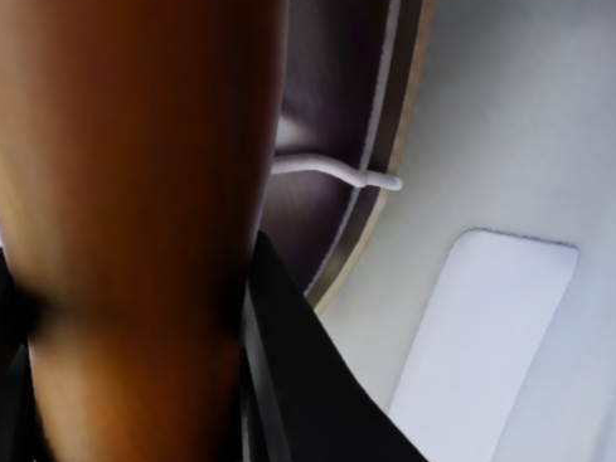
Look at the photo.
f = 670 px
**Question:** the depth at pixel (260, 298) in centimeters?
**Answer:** Approx. 7.2 centimeters

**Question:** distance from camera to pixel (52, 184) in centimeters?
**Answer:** Approx. 6.1 centimeters

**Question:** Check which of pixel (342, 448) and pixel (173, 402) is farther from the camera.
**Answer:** Pixel (173, 402)

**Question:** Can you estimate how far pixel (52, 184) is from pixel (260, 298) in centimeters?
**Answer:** Approx. 2.5 centimeters

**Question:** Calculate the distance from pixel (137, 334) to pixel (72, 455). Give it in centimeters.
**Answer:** Approx. 2.0 centimeters

